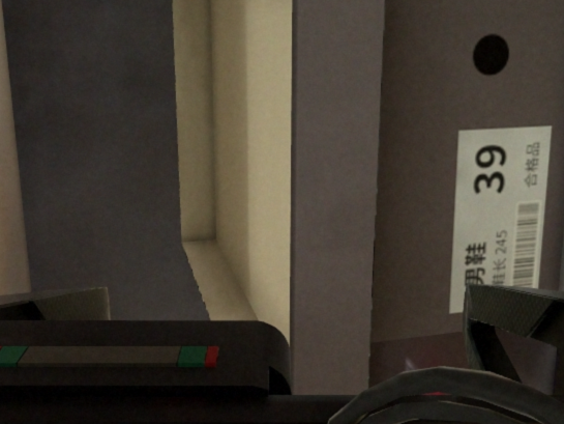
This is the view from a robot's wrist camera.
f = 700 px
**The spot at pixel (338, 301) — depth?**
24.5cm

**The spot at pixel (536, 273) — depth?**
32.9cm

**The spot at pixel (301, 280) — depth?**
23.9cm

**The spot at pixel (276, 61) — depth?**
34.7cm

**The spot at pixel (348, 104) — depth?**
22.6cm

